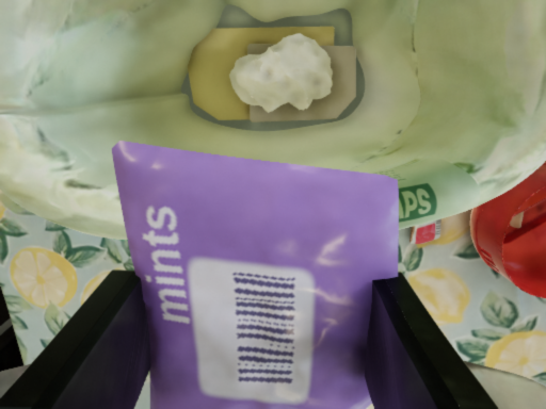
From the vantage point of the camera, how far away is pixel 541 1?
156 mm

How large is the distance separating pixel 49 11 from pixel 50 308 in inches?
15.17

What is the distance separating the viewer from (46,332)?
1.524ft

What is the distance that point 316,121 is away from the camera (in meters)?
0.385

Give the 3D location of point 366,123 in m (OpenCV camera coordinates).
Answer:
(0.083, -0.072, 0.340)

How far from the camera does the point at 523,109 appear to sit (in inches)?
7.15

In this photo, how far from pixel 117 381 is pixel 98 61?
224 millimetres

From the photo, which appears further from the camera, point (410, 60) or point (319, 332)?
point (410, 60)

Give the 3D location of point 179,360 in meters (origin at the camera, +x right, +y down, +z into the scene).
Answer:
(-0.019, 0.032, 0.079)

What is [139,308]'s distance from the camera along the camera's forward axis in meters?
0.073

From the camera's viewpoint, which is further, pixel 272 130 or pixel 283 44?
pixel 272 130

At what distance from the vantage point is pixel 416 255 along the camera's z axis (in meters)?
0.431

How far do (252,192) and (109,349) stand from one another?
0.034m

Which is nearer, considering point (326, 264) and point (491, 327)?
point (326, 264)

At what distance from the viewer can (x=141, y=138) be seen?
27.3 cm

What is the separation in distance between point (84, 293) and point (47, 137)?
309mm

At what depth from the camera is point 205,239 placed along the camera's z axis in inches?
2.79
